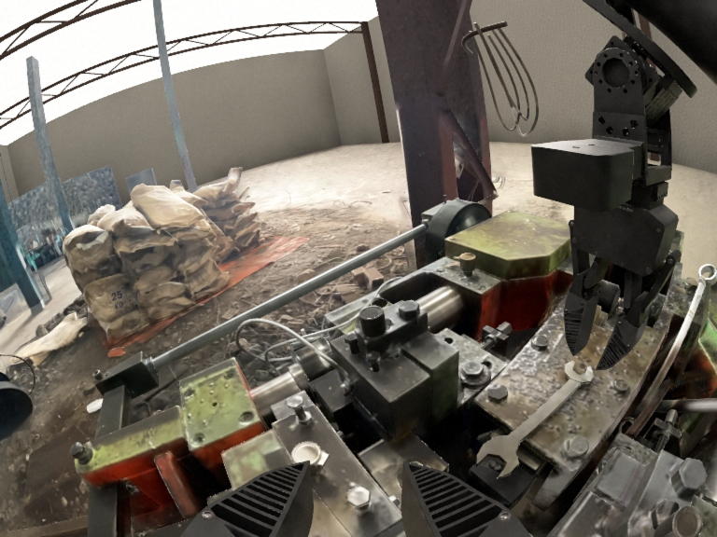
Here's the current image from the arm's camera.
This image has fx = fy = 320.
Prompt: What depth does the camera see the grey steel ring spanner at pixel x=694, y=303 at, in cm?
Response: Looks like 26.8 centimeters.

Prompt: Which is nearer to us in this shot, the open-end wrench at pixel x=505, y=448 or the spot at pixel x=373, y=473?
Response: That's the open-end wrench at pixel x=505, y=448.

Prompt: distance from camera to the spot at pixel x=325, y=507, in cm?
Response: The depth is 17.8 centimeters.

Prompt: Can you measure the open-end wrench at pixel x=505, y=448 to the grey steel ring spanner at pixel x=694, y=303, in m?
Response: 0.374 meters

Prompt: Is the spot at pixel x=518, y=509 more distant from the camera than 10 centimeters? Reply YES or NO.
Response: YES

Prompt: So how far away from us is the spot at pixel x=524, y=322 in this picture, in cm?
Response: The camera is 50.6 centimeters from the spot at pixel x=524, y=322.

